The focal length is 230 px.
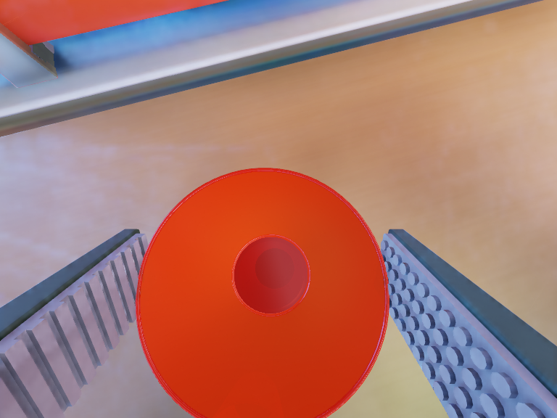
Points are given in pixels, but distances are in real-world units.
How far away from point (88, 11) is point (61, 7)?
0.99 inches

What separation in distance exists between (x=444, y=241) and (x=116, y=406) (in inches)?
17.70

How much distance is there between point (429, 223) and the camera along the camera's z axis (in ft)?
1.016

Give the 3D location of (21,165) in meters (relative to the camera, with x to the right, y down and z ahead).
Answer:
(-0.374, -0.063, 0.330)

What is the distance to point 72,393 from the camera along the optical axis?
47mm

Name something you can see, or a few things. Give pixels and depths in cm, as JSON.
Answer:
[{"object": "orange red plastic cup", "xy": [309, 311], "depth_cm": 12.3}]

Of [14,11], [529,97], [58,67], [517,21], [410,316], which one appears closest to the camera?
[410,316]

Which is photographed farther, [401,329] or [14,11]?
[14,11]

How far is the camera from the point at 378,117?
34.9 cm

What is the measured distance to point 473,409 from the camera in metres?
0.040

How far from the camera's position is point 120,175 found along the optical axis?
1.069ft

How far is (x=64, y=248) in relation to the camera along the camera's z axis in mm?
302

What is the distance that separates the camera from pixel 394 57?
0.375 m

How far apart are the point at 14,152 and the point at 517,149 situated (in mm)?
743

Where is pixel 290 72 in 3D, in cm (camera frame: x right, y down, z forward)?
(1.9, -22.1, 36.8)

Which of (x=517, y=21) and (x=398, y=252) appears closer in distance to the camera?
(x=398, y=252)

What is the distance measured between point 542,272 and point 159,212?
0.515 meters

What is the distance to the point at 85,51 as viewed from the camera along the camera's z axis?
0.320 metres
